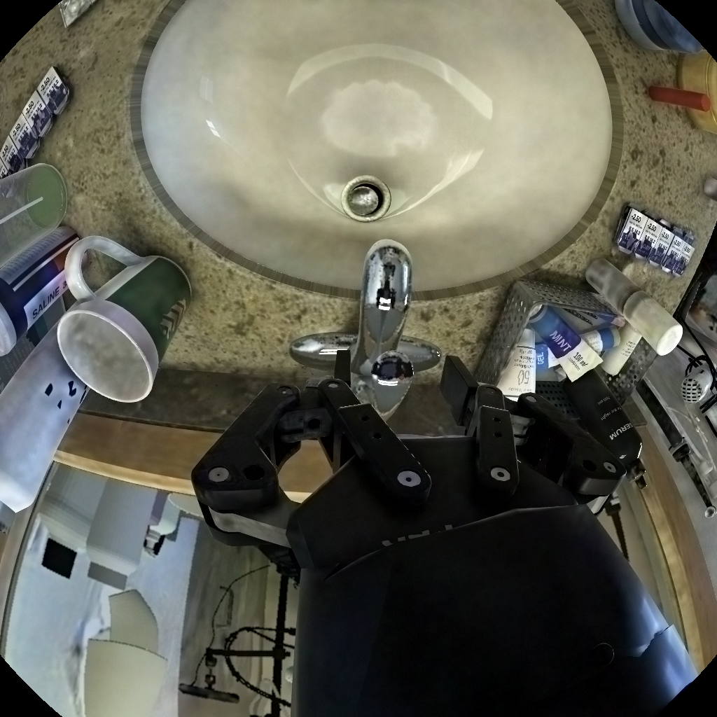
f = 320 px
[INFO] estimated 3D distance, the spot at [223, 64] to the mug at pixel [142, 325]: 269 mm.
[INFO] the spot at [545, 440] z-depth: 117 mm.
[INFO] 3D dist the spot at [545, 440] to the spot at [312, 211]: 354 mm.
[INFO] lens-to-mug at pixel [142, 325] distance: 186 mm.
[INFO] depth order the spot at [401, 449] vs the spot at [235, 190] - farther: The spot at [235, 190].
